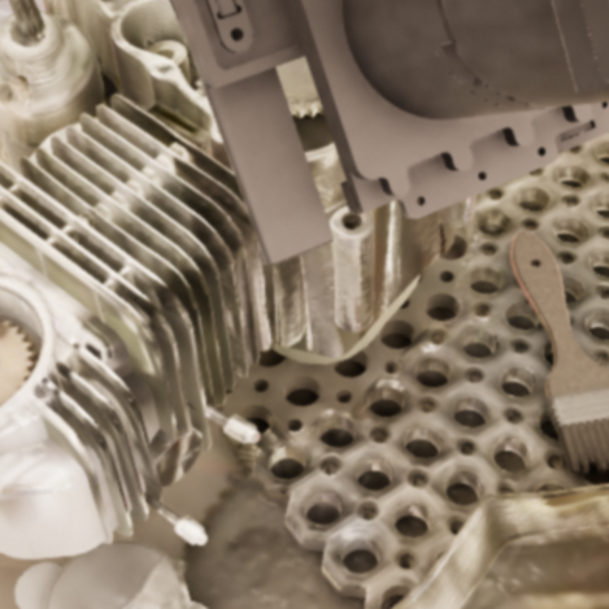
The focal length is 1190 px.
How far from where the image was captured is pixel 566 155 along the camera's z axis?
0.873 m

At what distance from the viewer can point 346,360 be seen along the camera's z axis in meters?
0.782

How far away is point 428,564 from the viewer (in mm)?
676

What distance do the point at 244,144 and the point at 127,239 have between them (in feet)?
0.730

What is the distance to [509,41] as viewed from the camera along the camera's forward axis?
0.239m

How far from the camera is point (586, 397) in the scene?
2.397 ft

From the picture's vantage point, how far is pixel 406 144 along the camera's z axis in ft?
1.041

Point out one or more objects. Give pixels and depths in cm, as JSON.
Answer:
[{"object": "flat paintbrush", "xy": [588, 405], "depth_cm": 72.7}]

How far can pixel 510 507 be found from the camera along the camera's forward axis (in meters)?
0.661

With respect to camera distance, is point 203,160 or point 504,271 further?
point 504,271

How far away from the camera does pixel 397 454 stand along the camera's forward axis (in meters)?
0.720

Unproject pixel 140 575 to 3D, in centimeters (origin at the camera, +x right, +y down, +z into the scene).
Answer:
(-8.8, 14.5, 62.9)

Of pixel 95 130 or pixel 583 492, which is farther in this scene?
pixel 583 492

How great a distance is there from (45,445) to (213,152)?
0.162 m

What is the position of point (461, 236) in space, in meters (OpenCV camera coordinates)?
(0.109, -0.048, 0.828)

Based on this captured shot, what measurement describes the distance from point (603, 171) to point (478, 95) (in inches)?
24.29

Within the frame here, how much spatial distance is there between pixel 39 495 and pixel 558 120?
29.3 cm

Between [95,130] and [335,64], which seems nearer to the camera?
[335,64]
